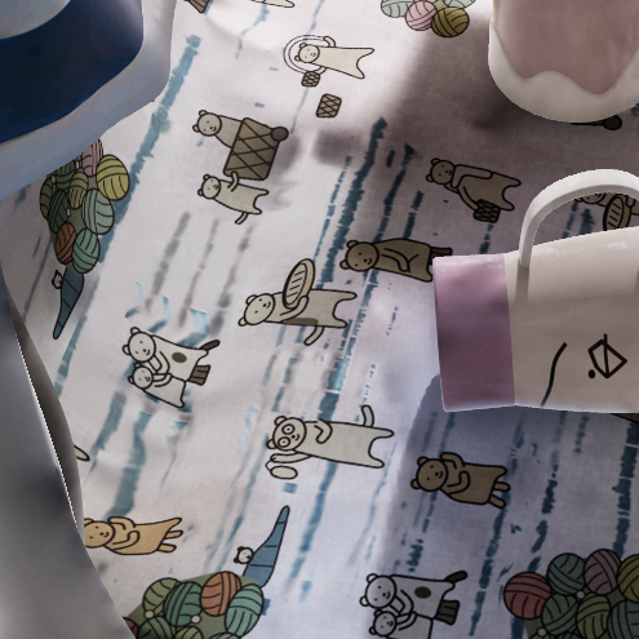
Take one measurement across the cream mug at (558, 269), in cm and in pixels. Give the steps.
True span ≈ 9.6 cm
Edge pixels: (554, 183), (565, 410)
Apparent span = √((565 − 554)² + (410 − 183)²) = 227 px
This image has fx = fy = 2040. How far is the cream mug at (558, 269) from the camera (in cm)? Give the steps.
Distance = focal length × true span ÷ apparent span = 2040 × 9.6 ÷ 227 = 86.3 cm
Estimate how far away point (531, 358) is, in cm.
83.7
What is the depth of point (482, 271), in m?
0.85
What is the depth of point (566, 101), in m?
0.98
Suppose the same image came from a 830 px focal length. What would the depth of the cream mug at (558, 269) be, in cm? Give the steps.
Distance = focal length × true span ÷ apparent span = 830 × 9.6 ÷ 227 = 35.1 cm
